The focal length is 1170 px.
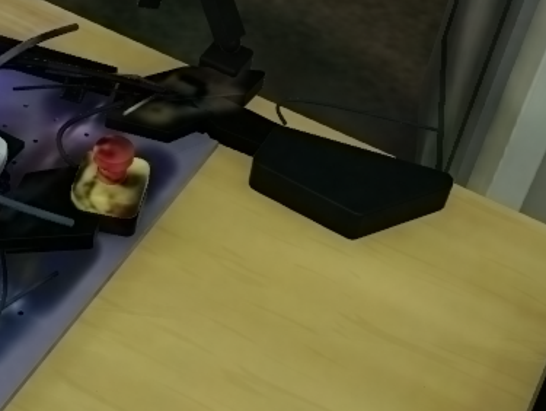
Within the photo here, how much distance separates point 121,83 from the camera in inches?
51.60

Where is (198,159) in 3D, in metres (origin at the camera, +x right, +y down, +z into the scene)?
(-0.082, -0.051, 1.287)

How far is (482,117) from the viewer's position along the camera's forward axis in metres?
2.005

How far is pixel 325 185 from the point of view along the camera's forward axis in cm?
124.4

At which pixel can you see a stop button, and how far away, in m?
(125,181), 1.179 m

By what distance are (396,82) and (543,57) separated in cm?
116.1

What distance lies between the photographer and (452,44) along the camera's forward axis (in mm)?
2513

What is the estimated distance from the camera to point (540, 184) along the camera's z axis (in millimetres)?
1951

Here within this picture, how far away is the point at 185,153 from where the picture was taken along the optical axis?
1.290m

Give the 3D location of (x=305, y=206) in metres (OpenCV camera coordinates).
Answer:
(0.034, 0.001, 1.254)

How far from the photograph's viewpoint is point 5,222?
45.48 inches

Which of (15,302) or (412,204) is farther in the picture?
(412,204)

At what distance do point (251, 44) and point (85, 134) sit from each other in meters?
1.667

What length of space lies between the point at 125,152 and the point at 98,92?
0.674 ft

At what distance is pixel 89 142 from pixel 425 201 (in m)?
0.373

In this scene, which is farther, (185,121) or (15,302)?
(185,121)

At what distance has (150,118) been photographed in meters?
1.295
